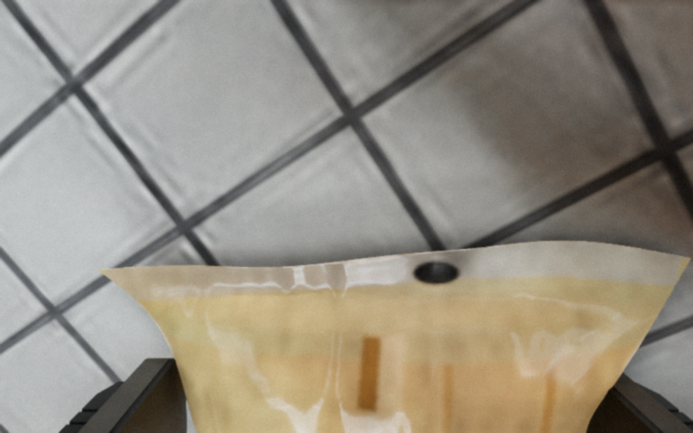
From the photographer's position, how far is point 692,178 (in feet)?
0.303

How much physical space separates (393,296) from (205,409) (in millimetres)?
44

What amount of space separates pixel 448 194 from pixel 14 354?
126 millimetres

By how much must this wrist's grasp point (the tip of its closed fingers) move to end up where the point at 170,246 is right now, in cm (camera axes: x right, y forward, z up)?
(-4.8, 0.1, 3.3)

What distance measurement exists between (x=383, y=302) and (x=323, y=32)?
2.11 inches

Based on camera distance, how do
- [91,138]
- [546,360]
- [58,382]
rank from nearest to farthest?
[546,360] → [91,138] → [58,382]

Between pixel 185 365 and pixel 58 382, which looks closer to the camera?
pixel 185 365

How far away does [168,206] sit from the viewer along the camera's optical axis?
0.110 meters

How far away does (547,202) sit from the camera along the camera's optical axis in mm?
98

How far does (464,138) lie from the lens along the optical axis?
0.096 metres

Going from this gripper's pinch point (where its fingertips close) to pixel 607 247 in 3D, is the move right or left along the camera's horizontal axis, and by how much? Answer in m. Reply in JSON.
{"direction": "right", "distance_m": 0.041}

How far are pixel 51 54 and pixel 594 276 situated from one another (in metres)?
0.118

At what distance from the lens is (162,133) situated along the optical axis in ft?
0.342

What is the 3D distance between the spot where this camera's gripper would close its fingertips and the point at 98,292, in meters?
0.073

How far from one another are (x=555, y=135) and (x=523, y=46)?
1.8 cm

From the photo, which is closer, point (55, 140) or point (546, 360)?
point (546, 360)

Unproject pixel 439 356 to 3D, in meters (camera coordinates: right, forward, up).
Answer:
(0.017, 0.087, -0.025)

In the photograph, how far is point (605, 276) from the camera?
0.287ft

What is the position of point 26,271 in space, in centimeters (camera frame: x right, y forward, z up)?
(-8.2, 12.3, -1.4)

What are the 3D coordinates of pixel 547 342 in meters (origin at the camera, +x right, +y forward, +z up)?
(0.036, 0.087, -0.023)

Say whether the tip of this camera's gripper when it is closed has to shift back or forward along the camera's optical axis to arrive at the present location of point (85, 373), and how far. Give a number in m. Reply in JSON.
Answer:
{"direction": "forward", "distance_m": 0.019}

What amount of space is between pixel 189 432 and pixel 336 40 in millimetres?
112

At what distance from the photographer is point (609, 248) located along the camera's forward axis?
0.086m

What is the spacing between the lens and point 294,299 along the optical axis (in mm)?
97

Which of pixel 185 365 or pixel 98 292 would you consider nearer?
pixel 185 365

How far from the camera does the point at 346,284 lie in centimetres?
9.5

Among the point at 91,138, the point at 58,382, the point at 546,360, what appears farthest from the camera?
the point at 58,382
